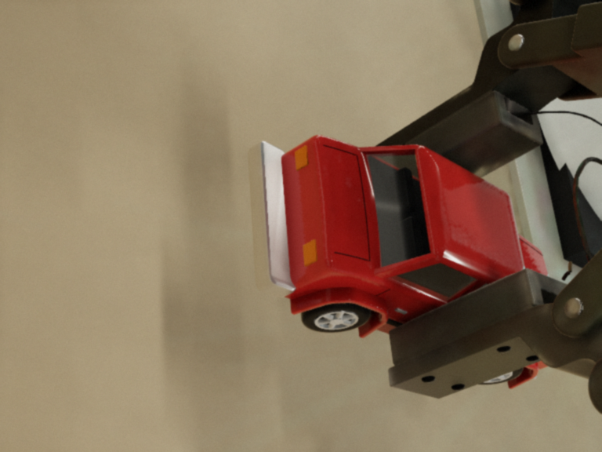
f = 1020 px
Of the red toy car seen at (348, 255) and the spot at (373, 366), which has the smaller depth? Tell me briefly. The red toy car seen at (348, 255) is closest.
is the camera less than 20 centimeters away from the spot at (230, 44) no
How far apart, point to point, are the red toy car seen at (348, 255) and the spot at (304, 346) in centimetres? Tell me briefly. That's roughly 10.5 centimeters.
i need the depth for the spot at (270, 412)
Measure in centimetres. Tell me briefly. It's about 32.1 centimeters away.
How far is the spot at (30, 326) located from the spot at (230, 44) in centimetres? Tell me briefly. My estimate is 15.3 centimeters.
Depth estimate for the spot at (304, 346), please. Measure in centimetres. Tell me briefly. Looks like 34.5 centimeters.
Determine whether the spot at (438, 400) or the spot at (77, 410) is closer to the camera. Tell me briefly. Going with the spot at (77, 410).
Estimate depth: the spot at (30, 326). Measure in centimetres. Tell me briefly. Looks like 27.1 centimeters.
